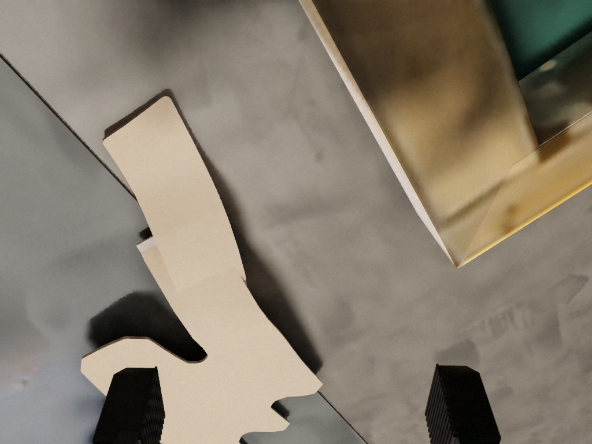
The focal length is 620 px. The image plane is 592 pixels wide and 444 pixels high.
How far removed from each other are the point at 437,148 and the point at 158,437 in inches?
3.75

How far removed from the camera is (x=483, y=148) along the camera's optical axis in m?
0.163

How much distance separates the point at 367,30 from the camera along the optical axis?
0.435 ft

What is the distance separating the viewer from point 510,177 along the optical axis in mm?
172

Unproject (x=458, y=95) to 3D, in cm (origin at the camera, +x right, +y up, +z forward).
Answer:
(3.9, 3.0, 15.0)

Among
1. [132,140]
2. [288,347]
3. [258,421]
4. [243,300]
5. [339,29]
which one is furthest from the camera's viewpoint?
[258,421]

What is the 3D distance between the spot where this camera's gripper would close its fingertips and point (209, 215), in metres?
0.072

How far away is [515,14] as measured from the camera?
0.560 ft

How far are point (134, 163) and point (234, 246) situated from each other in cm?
4.0

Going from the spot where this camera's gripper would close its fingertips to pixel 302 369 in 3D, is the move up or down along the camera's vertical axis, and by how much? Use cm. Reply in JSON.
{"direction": "down", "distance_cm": 2.3}

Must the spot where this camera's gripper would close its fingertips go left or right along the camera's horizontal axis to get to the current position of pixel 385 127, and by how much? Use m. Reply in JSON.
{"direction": "right", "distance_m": 0.022}

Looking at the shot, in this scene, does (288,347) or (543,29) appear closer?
(543,29)

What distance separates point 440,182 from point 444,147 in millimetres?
11

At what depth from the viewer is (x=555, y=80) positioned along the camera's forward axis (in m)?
0.178

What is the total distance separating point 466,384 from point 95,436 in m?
0.072

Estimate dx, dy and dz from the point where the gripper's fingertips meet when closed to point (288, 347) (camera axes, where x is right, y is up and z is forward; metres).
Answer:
(-0.003, -0.010, 0.094)

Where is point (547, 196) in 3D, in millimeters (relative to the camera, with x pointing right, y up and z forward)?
(73, 7, 181)

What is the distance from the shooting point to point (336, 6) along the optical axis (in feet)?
0.418

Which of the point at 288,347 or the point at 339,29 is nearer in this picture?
the point at 339,29

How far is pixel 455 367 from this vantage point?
0.130 metres

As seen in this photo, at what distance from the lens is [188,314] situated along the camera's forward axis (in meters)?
0.205

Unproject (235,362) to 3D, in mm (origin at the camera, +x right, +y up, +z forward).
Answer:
(-22, -52, 228)

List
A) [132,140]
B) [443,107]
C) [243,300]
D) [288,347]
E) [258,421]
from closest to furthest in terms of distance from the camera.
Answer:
1. [443,107]
2. [132,140]
3. [243,300]
4. [288,347]
5. [258,421]

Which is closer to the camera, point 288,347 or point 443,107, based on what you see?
point 443,107

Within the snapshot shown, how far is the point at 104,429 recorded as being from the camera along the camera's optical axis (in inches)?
4.60

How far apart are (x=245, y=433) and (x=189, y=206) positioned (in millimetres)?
131
